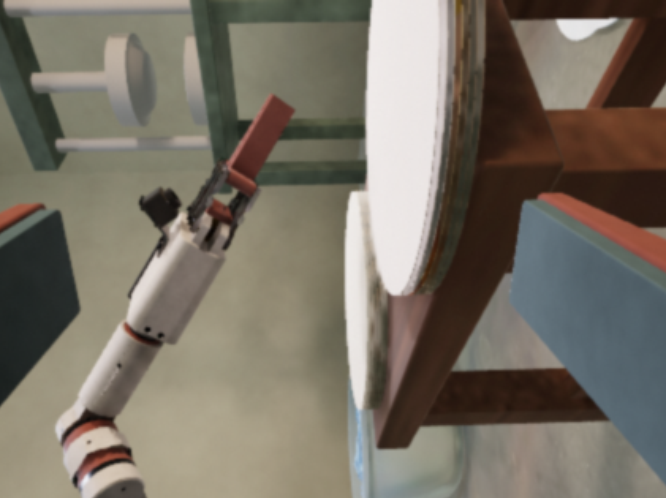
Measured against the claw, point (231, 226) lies left.
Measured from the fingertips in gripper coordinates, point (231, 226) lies 5 cm to the left, 9 cm down and 31 cm forward.
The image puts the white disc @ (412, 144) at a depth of 23 cm.
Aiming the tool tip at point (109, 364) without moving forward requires 16 cm to the left and 20 cm down.
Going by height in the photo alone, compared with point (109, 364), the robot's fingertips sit higher.
